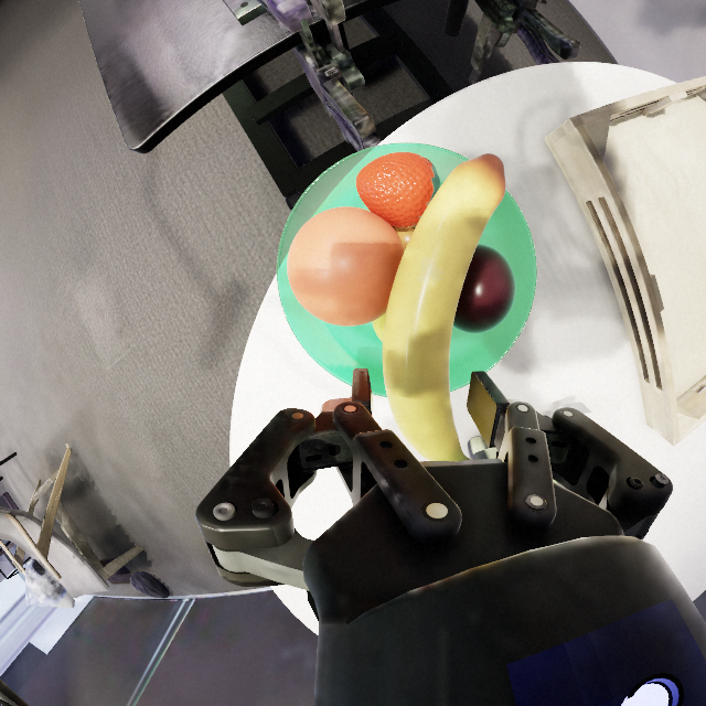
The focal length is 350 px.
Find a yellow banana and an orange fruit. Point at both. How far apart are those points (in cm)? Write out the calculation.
Yellow banana: pixel (423, 298), depth ≈ 16.0 cm
Orange fruit: pixel (328, 247), depth ≈ 16.7 cm
Difference in the image plane ≈ 5.3 cm
Depth difference = 16.7 - 16.0 = 0.7 cm
Straight-line distance = √(difference in the image plane² + depth difference²) = √(5.3² + 0.7²) = 5.3 cm
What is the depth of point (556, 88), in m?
0.206
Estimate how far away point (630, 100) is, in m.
0.156
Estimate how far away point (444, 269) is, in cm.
15.7
